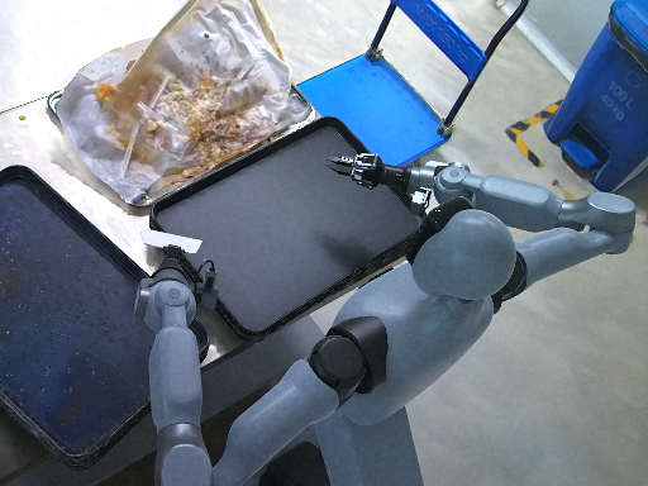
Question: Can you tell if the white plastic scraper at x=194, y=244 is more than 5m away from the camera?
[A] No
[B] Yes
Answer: [A]

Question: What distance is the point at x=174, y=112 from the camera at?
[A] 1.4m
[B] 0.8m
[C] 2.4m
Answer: [C]

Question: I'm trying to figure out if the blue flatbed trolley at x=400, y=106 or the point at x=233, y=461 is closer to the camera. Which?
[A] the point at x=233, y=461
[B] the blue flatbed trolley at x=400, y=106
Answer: [A]

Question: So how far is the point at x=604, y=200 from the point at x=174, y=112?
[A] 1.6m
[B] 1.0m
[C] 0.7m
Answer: [B]

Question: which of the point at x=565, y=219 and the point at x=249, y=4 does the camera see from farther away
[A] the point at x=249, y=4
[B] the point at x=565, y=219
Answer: [A]

